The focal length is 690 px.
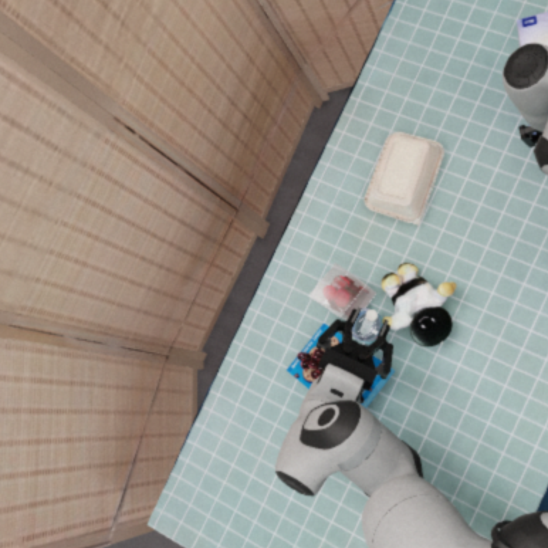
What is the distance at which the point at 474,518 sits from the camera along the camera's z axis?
1271 millimetres

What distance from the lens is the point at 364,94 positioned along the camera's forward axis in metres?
1.512

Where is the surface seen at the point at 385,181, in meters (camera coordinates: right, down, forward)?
(0.226, -0.188, 1.402)

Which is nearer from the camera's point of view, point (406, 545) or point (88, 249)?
point (406, 545)

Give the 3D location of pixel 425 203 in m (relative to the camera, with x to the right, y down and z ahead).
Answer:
(0.310, -0.144, 1.411)

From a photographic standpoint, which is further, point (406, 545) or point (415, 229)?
point (415, 229)

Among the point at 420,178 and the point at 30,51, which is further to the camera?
the point at 420,178

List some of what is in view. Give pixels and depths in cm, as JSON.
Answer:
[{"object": "beige plastic food box", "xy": [409, 154], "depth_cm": 139.6}, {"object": "clear plastic box", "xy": [342, 283], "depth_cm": 133.8}]

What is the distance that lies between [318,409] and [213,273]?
118.9cm

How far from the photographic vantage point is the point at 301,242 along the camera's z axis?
149.3cm

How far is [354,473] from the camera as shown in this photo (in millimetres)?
990

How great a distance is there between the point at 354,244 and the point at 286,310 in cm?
20.0

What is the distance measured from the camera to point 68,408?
5.417 feet

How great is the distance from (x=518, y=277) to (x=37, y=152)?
0.957 m

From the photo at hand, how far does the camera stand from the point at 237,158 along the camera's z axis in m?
2.030

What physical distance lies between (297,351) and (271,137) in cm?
92.7

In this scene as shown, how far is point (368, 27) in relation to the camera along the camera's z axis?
6.594 ft

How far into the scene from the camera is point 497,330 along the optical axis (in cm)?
132.3
